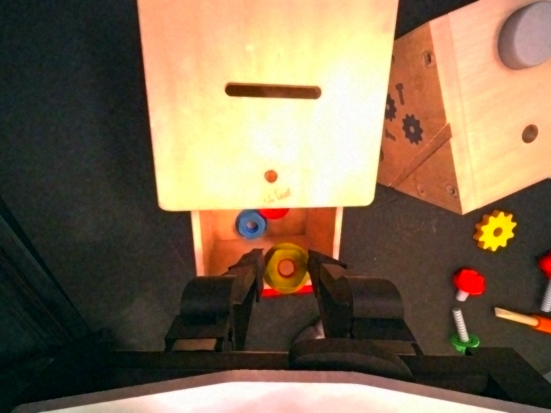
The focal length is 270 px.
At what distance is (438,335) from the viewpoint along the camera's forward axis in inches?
15.43

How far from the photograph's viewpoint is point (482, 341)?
410 mm

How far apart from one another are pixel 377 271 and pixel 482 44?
0.853 ft

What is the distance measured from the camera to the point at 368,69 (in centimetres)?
16.8

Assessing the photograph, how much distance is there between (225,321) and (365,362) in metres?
0.05

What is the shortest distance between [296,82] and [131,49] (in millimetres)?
173

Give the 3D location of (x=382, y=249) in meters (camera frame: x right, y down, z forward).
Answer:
(0.136, 0.055, 0.337)

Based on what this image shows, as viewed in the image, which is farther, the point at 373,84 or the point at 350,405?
the point at 373,84

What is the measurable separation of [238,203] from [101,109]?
0.580ft

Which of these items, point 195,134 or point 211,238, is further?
point 211,238

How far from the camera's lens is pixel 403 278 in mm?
354

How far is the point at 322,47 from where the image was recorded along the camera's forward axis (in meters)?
0.16

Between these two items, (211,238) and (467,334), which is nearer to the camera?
(211,238)

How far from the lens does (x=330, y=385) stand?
0.205ft

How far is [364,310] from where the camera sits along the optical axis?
10.1 cm

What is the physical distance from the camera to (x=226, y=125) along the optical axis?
164mm

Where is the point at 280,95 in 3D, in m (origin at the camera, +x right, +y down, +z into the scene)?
(0.005, -0.109, 0.260)

